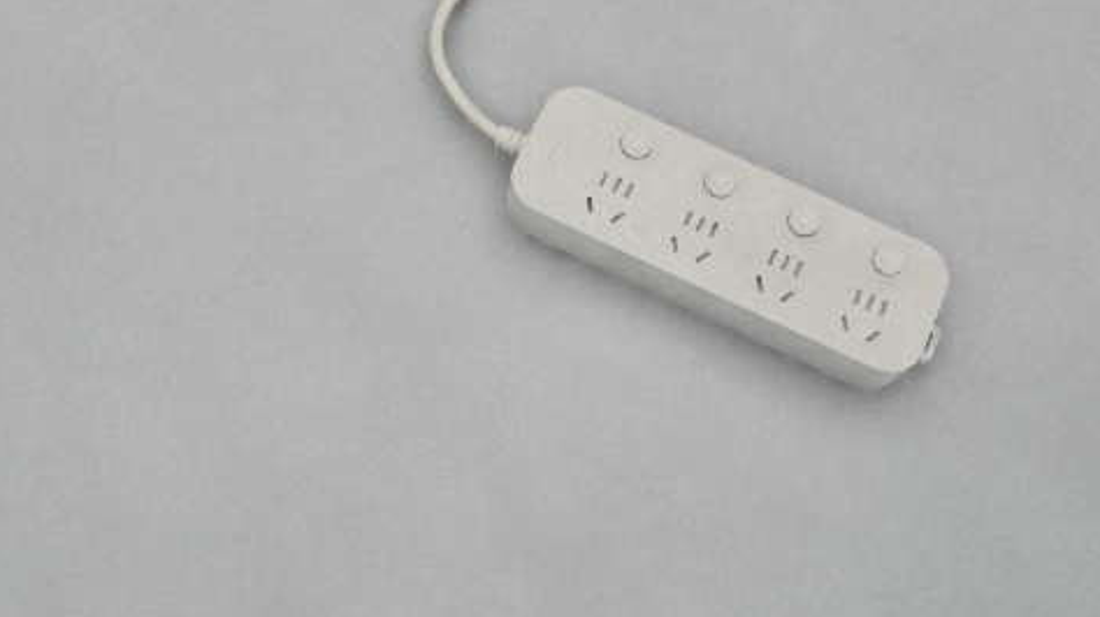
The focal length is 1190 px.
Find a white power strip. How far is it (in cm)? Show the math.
Pixel: (804, 279)
Endpoints: (499, 134), (939, 337)
Size in pixels = sqrt((939 - 499)^2 + (337 - 134)^2) = 485 px
Physical size ≈ 22.2 cm
Depth = focal length * physical size / size in pixels = 1190 * 22.2 / 485 = 54.5 cm
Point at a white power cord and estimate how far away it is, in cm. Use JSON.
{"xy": [437, 33], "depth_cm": 57.3}
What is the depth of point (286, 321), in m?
0.543
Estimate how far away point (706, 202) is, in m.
0.542
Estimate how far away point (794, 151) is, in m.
0.590
